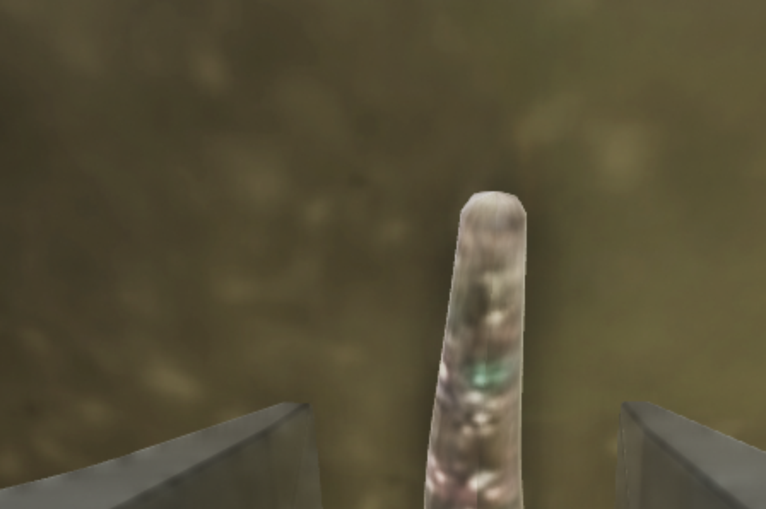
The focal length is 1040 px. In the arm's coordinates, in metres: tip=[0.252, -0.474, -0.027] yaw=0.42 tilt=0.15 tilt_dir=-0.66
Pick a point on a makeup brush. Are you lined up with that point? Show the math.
Makeup brush: at (474, 506)
Going straight down, the gripper lands at: (465, 423)
Error right in the image: about 0.001 m
Error up in the image: about -0.010 m
Image right, in the arm's axes = (cos(yaw), sin(yaw)) = (cos(0.42), sin(0.42)) = (0.913, 0.408)
Image up, in the arm's axes = (-sin(yaw), cos(yaw)) = (-0.408, 0.913)
Move = error right * image right + error up * image up = 0.001 * (0.913, 0.408) + (-0.010) * (-0.408, 0.913) = (0.005, -0.009) m
Goal = tip + move = (0.252, -0.474) + (0.005, -0.009) = (0.257, -0.483) m
Distance to move = sqrt(0.005^2 + (-0.009)^2) = 0.010 m
Lined up (within 0.02 m)? 0.010 < 0.02, so yes
